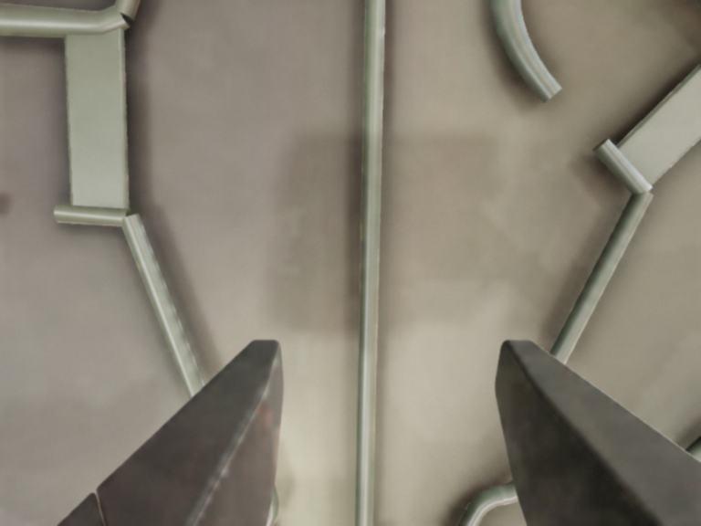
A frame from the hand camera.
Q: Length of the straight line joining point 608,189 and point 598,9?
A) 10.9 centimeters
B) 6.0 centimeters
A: B) 6.0 centimeters
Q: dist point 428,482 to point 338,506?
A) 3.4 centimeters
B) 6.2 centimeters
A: A) 3.4 centimeters
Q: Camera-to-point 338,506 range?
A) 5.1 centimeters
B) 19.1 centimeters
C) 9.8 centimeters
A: B) 19.1 centimeters
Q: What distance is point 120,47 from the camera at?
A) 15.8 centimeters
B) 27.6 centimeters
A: A) 15.8 centimeters
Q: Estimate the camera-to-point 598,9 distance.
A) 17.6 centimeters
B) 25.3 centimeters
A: A) 17.6 centimeters
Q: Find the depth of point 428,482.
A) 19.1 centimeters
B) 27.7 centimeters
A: A) 19.1 centimeters
